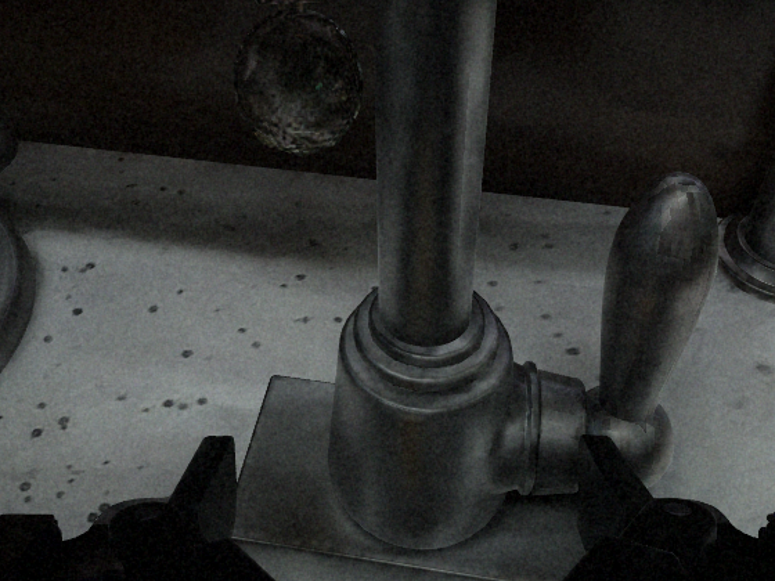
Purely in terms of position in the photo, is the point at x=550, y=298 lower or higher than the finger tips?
higher
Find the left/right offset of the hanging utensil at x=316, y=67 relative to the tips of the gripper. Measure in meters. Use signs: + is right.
-0.024
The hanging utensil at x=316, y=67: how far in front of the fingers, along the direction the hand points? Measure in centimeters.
6.0
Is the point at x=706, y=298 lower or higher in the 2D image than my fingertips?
higher
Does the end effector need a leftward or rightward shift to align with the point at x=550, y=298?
right
